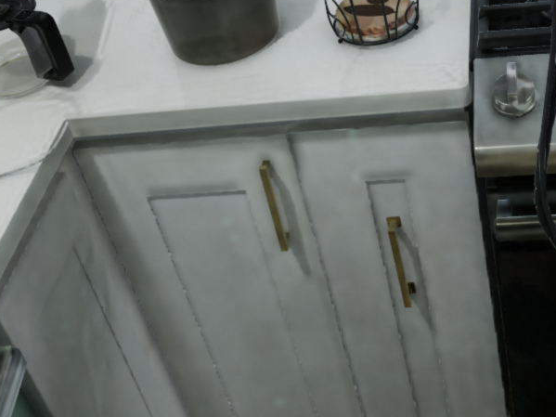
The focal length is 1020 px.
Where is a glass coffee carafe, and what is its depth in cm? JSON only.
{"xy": [28, 51], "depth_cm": 128.9}
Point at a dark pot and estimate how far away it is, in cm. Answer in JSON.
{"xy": [197, 13], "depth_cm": 125.6}
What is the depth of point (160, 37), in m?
1.392
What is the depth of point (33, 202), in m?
1.177
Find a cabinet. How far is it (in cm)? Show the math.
Location: (403, 251)
Endpoints: (332, 301), (489, 280)
Apparent span = sqrt((489 - 332)^2 + (301 - 280)^2) = 158 px
True span ≈ 23.3 cm
Depth = focal length * true span / apparent span = 1020 * 23.3 / 158 = 150.4 cm
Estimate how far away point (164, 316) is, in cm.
151.3
